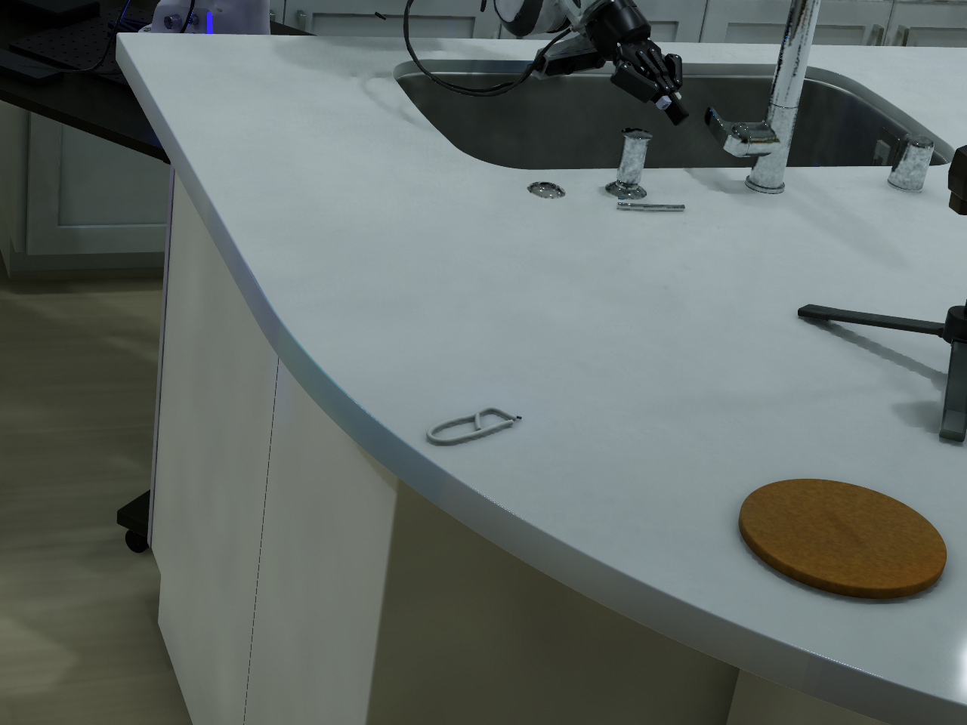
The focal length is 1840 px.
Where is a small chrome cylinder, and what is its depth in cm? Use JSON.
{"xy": [912, 162], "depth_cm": 238.6}
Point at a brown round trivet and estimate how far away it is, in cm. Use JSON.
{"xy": [883, 531], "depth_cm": 160.2}
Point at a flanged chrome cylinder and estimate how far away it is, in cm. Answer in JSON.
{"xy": [632, 139], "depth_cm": 222.0}
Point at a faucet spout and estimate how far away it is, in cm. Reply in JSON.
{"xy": [794, 80], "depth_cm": 226.8}
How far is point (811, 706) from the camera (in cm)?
192.4
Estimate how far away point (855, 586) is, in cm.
151.7
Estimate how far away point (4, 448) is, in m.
3.31
